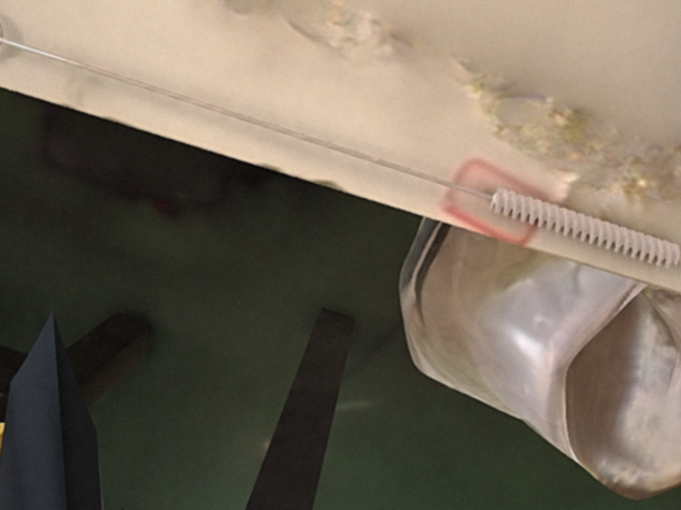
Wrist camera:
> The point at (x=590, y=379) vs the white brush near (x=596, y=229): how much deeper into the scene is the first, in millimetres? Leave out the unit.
284
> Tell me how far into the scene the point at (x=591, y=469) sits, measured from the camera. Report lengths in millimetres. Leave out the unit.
540
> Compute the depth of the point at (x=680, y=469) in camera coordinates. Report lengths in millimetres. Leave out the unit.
570
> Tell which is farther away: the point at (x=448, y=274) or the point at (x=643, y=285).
point at (x=448, y=274)
